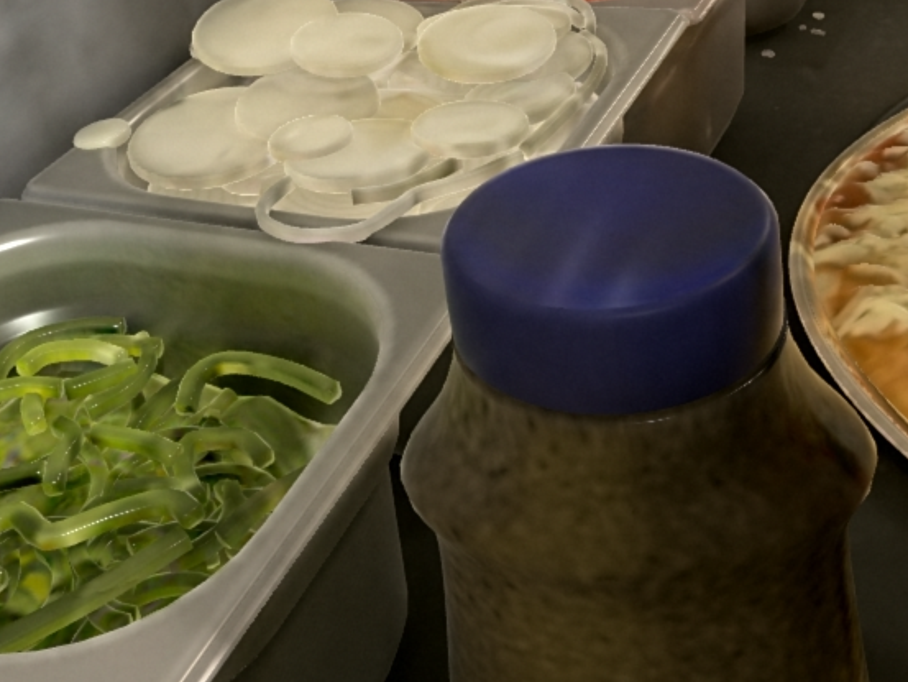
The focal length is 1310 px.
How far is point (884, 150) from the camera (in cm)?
51.6
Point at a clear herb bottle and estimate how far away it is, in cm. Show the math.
Position in the image: (718, 649)
Edge pixels: (441, 559), (850, 545)
Apparent span = √((850 - 441)² + (559 - 545)²) = 409 px
Physical span ≈ 7.4 cm
Distance from the camera = focal length × physical span / apparent span = 1310 × 7.4 / 409 = 23.7 cm
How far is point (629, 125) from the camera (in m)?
0.52
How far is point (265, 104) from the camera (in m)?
0.44
